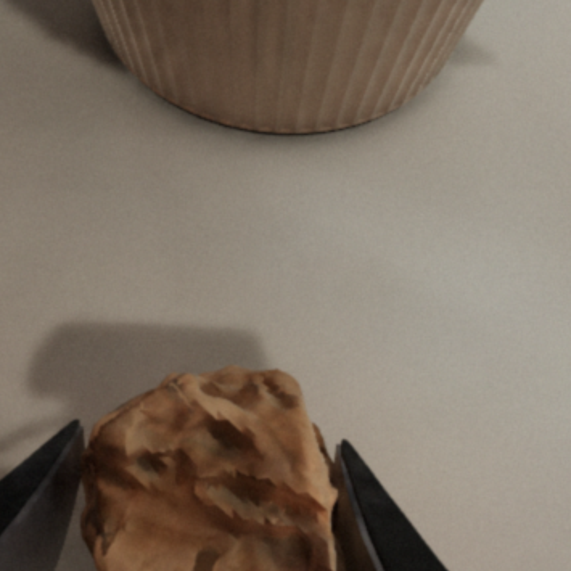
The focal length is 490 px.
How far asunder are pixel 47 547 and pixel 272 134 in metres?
0.183

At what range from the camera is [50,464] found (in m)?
0.086

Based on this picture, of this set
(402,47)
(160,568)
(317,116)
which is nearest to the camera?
(160,568)

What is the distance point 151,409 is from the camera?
7.1cm

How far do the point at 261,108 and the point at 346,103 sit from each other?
1.43 inches

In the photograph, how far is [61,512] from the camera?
89 millimetres

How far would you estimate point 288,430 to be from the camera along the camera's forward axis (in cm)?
7.3

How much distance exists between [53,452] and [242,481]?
0.039m

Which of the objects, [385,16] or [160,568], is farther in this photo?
[385,16]

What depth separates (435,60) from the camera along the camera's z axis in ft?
0.698

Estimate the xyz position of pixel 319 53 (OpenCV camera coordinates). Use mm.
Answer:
(12, -84, 176)

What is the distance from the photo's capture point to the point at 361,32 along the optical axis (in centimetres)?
16.9

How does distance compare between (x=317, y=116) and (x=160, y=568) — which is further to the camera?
(x=317, y=116)

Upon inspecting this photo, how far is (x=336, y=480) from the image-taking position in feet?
0.331

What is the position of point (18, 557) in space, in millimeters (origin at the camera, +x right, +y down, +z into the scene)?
(-40, 41, 75)

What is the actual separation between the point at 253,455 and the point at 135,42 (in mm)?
185

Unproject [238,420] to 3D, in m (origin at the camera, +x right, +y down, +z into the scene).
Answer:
(-0.007, 0.020, 0.072)

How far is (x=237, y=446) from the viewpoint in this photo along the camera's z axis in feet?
0.245

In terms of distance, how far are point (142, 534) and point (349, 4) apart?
157 millimetres

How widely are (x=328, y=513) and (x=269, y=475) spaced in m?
0.011

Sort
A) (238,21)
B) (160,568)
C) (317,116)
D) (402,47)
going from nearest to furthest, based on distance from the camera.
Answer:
(160,568) < (238,21) < (402,47) < (317,116)

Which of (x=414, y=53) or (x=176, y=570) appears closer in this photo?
(x=176, y=570)

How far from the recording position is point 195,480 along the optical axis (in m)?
0.070
